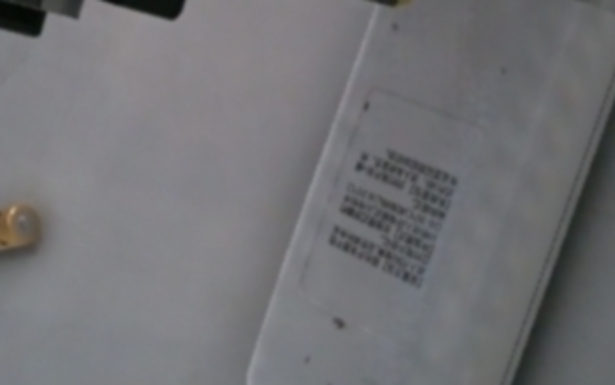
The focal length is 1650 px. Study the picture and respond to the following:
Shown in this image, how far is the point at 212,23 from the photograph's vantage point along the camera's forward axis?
0.383 metres

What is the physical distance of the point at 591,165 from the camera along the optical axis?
298mm

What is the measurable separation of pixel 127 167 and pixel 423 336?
125mm

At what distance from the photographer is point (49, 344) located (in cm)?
40.4

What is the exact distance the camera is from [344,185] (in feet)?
1.029

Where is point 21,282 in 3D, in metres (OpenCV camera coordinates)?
(-0.072, 0.023, 0.418)

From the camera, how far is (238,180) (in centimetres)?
36.6

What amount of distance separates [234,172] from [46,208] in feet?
0.231

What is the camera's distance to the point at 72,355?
0.397m

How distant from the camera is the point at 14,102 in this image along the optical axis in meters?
0.436

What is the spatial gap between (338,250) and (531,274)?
0.128ft

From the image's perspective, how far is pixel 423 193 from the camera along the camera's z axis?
0.980 feet

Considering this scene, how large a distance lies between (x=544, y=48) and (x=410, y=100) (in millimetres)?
30

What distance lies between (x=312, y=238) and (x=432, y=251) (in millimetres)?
31

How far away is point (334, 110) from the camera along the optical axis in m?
0.348

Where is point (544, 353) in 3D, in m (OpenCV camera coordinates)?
(0.042, 0.029, 0.298)

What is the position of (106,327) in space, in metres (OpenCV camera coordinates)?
(-0.047, 0.032, 0.390)
